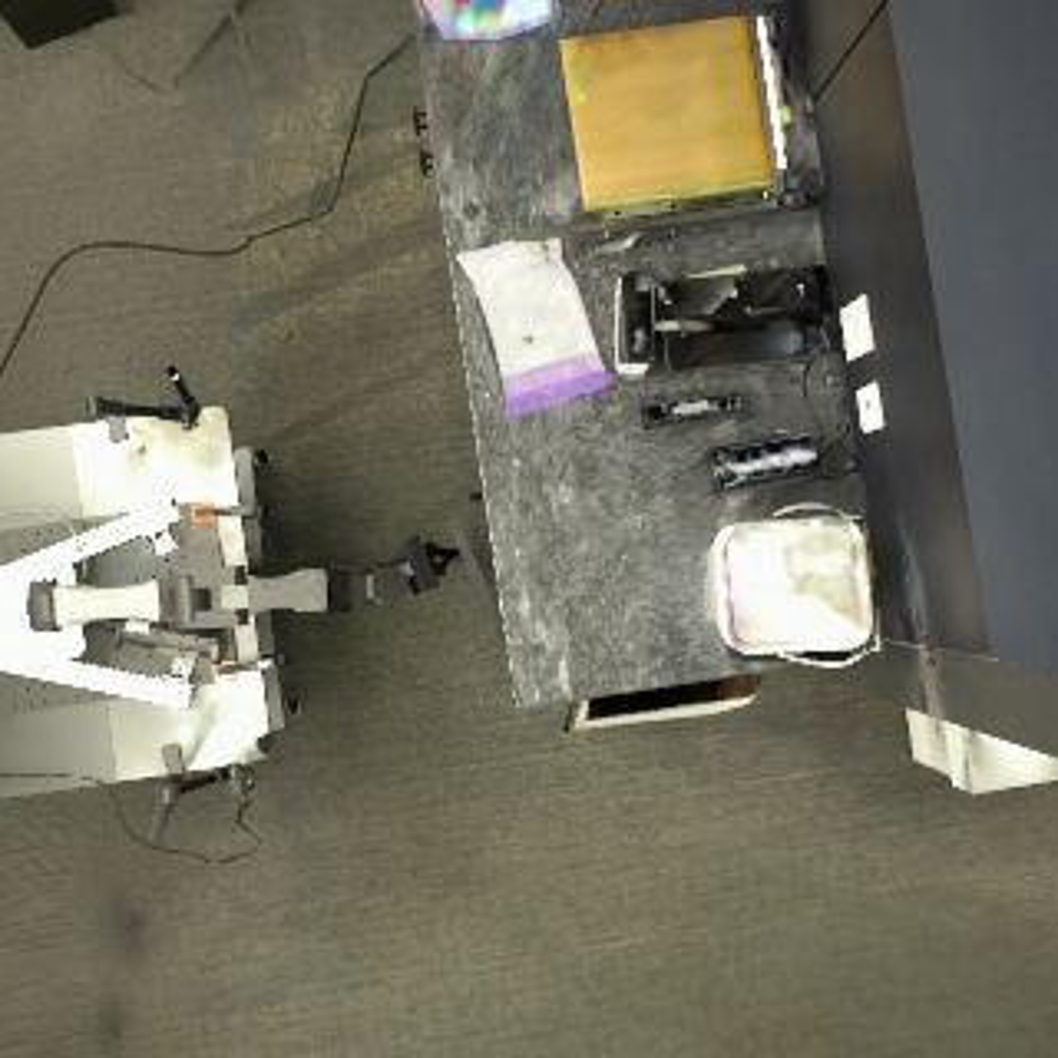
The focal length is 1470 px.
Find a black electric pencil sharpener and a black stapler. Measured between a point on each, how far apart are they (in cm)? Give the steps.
Black electric pencil sharpener: pixel (788, 451), depth ≈ 231.1 cm
Black stapler: pixel (712, 405), depth ≈ 236.1 cm
Offset across the image ≈ 13.8 cm
Depth offset = 236.1 − 231.1 = 5.0 cm
Total distance = √(offset across the image² + depth offset²) = √(13.8² + 5.0²) = 14.7 cm
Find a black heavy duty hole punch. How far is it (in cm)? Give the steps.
Location: (772, 319)
Edge pixels: (661, 323), (829, 305)
Size in pixels = √((829 − 661)² + (323 − 305)²) = 169 px
Real size ≈ 27.8 cm
Depth = focal length × real size ÷ size in pixels = 1470 × 27.8 ÷ 169 = 241.8 cm
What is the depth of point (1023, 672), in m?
1.805
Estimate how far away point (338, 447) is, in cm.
323.7
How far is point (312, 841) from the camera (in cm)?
321.3
